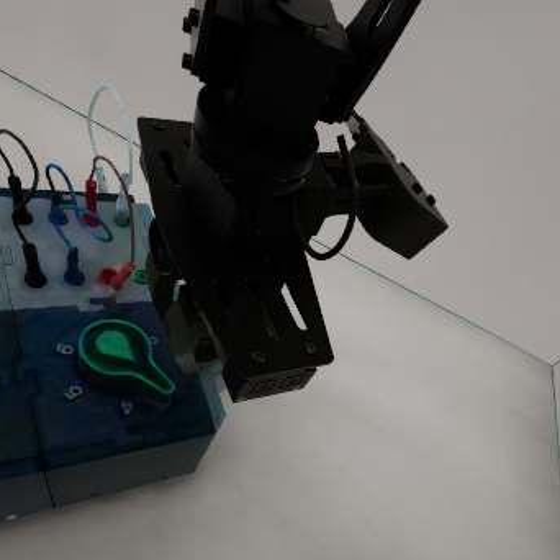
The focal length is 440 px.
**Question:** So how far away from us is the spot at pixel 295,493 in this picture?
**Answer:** Approximately 0.339 meters

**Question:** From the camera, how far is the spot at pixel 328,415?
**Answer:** Approximately 0.409 meters

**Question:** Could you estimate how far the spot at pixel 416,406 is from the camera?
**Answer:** Approximately 0.457 meters

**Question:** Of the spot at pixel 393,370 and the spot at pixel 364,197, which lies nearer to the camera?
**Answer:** The spot at pixel 364,197

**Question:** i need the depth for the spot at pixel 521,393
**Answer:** Approximately 0.534 meters

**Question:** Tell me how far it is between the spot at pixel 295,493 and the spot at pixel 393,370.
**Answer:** Approximately 0.196 meters

